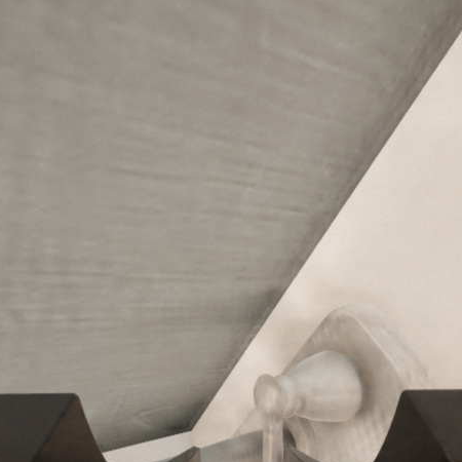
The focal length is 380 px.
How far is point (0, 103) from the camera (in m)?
0.106
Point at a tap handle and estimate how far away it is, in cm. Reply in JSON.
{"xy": [331, 397], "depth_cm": 15.0}
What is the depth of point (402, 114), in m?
0.176
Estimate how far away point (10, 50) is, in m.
0.099
